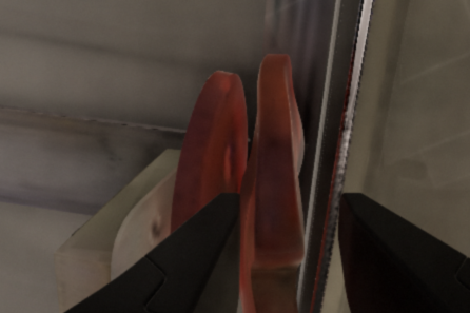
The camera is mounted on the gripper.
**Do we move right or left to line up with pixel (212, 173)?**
I'm going with left.

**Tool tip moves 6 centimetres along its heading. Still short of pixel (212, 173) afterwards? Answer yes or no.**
No.

